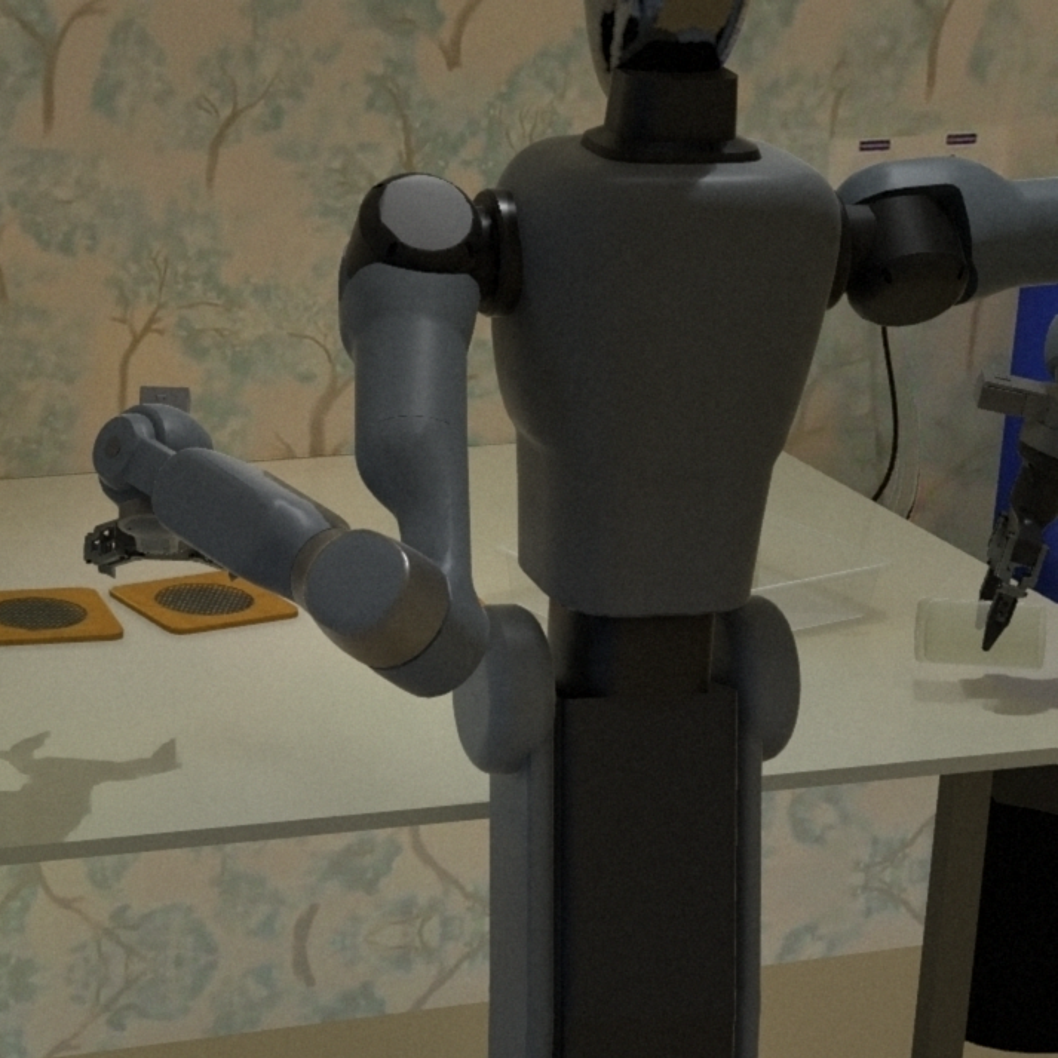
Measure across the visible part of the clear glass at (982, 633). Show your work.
Physical size ≈ 12.5 cm
Edges: (914, 629), (1045, 637)
Apparent size = √((1045 − 914)² + (637 − 629)²) = 131 px
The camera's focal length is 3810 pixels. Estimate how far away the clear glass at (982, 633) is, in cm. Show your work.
Distance = focal length × physical size ÷ apparent size = 3810 × 12.5 ÷ 131 = 363.5 cm
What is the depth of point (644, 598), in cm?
310.3
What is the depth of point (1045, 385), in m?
3.561
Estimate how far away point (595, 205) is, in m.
2.977
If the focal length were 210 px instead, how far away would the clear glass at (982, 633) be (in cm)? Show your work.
Distance = focal length × physical size ÷ apparent size = 210 × 12.5 ÷ 131 = 20.0 cm
